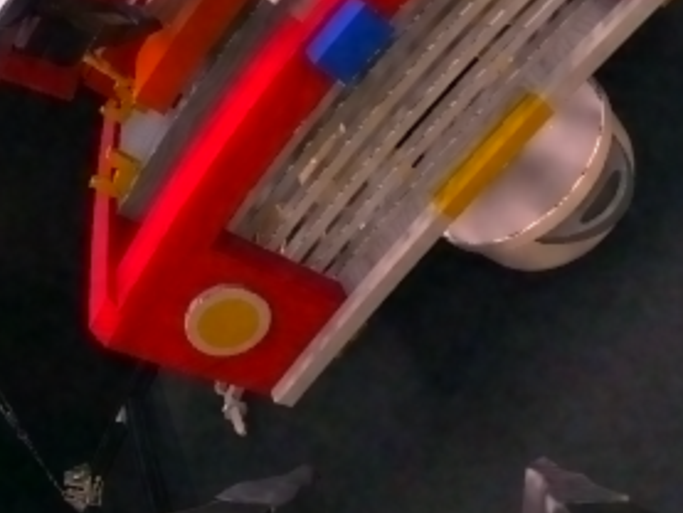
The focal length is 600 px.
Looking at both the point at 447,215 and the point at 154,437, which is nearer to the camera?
the point at 447,215

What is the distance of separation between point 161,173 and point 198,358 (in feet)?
0.311

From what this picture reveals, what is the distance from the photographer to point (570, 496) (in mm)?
92

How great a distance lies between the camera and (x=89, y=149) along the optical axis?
1.767 ft

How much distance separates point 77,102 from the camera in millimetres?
513

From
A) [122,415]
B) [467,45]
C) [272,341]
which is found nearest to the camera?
[467,45]

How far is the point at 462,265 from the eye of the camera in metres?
0.363

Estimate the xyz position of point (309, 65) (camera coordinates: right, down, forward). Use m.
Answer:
(-0.013, -0.067, 0.205)

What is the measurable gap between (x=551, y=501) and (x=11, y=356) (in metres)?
0.651

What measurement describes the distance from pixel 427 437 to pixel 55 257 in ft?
1.422

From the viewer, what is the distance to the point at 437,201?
254 mm

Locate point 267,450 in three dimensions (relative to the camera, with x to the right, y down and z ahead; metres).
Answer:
(-0.061, 0.147, 0.447)

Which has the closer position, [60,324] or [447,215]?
[447,215]

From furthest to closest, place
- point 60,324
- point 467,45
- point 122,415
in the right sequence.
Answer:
1. point 122,415
2. point 60,324
3. point 467,45

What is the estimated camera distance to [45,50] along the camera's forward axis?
22.8 centimetres

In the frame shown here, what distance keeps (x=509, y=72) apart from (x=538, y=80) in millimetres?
15

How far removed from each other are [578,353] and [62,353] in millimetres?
558

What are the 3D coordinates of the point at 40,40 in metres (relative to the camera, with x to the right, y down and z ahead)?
(-0.129, -0.091, 0.222)

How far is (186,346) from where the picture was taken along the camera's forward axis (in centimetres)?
26.2

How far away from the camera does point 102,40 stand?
0.254 metres

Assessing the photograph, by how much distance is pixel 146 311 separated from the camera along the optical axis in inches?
9.63

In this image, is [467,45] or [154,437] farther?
[154,437]

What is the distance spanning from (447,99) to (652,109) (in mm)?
131
